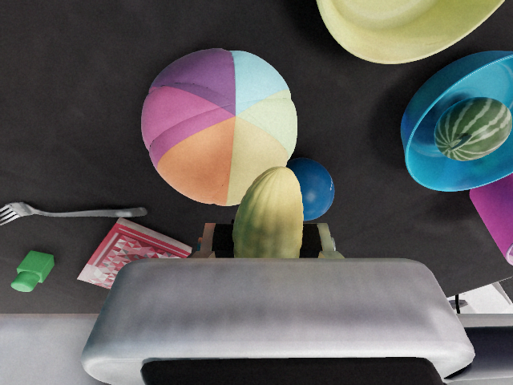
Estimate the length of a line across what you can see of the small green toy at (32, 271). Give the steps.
Real size ≈ 3.9 cm
Edge pixels: (20, 263), (44, 279)
Size in the image = √((44 − 20)² + (279 − 263)²) = 29 px
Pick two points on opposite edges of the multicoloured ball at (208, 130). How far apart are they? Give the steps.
Real size ≈ 9.7 cm
Edge pixels: (158, 172), (278, 73)
Size in the image = √((278 − 158)² + (172 − 73)²) = 156 px
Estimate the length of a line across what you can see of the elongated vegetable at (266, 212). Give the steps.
Real size ≈ 2.6 cm
Edge pixels: (237, 212), (302, 212)
Size in the image = 302 − 237 = 65 px
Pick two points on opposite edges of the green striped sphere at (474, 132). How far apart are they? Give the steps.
Real size ≈ 4.8 cm
Edge pixels: (459, 101), (486, 155)
Size in the image = √((486 − 459)² + (155 − 101)²) = 60 px
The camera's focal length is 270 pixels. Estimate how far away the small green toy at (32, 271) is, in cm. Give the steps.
Distance = focal length × real size / size in the image = 270 × 3.9 / 29 = 36.3 cm
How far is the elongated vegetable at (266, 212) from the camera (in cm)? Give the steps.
Distance = focal length × real size / size in the image = 270 × 2.6 / 65 = 10.8 cm
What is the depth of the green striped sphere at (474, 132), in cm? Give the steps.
Distance = focal length × real size / size in the image = 270 × 4.8 / 60 = 21.6 cm
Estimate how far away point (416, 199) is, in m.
0.321
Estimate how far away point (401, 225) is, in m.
0.353
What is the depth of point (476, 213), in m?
0.337
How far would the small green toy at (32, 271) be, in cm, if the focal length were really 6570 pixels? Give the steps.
Distance = focal length × real size / size in the image = 6570 × 3.9 / 29 = 883.6 cm
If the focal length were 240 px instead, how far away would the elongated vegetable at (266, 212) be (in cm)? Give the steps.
Distance = focal length × real size / size in the image = 240 × 2.6 / 65 = 9.6 cm
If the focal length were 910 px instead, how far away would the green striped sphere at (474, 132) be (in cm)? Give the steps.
Distance = focal length × real size / size in the image = 910 × 4.8 / 60 = 72.8 cm
